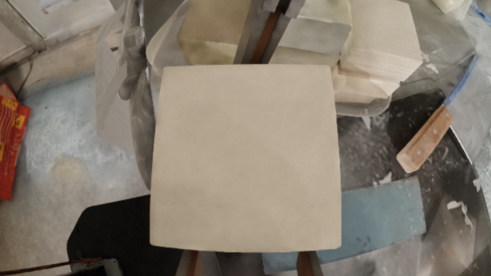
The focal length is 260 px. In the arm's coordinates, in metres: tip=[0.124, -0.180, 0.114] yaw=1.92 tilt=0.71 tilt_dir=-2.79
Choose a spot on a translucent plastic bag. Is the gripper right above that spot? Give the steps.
Translucent plastic bag: pixel (106, 109)
Where the gripper would land: (248, 232)
Gap right in the picture ≈ -0.240 m
Gap up in the picture ≈ 0.173 m
Picture right, in the arm's axes = (cos(yaw), sin(yaw)) = (cos(1.92), sin(1.92)) = (-0.342, 0.940)
Picture up, in the arm's axes = (-sin(yaw), cos(yaw)) = (-0.940, -0.342)
Move = gap right × picture right + gap up × picture up = -0.240 × (-0.342, 0.940) + 0.173 × (-0.940, -0.342) = (-0.081, -0.285) m
Target = tip + move = (0.124, -0.180) + (-0.081, -0.285) = (0.043, -0.465) m
Length of the move = √((-0.081)² + (-0.285)²) = 0.296 m
Lined up (within 0.02 m)? 0.296 ≥ 0.02, so no
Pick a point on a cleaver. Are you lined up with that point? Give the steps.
Cleaver: pixel (470, 120)
Where the gripper would land: (248, 232)
Gap right in the picture ≈ 0.328 m
Gap up in the picture ≈ 0.119 m
Picture right, in the arm's axes = (cos(yaw), sin(yaw)) = (cos(1.92), sin(1.92)) = (-0.342, 0.940)
Picture up, in the arm's axes = (-sin(yaw), cos(yaw)) = (-0.940, -0.342)
Move = gap right × picture right + gap up × picture up = 0.328 × (-0.342, 0.940) + 0.119 × (-0.940, -0.342) = (-0.224, 0.268) m
Target = tip + move = (0.124, -0.180) + (-0.224, 0.268) = (-0.100, 0.088) m
Length of the move = √((-0.224)² + 0.268²) = 0.349 m
Lined up (within 0.02 m)? 0.349 ≥ 0.02, so no
